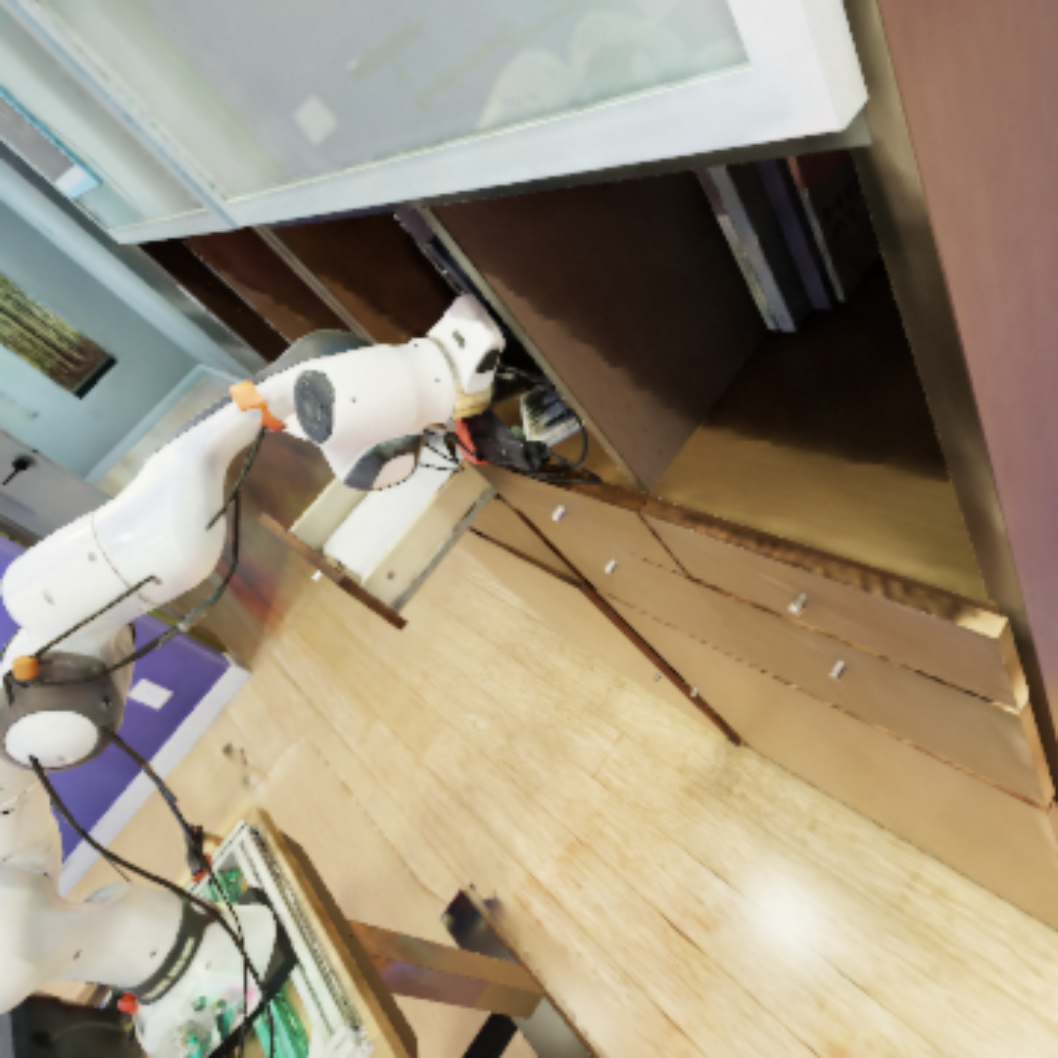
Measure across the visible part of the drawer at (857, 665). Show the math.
True size: about 36.1 cm
Edges: (693, 587), (1043, 755)
Size in the image = sqrt((1043 - 693)^2 + (755 - 587)^2) = 388 px
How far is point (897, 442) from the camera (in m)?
0.593
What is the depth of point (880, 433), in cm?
60.8
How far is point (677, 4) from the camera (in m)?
0.241
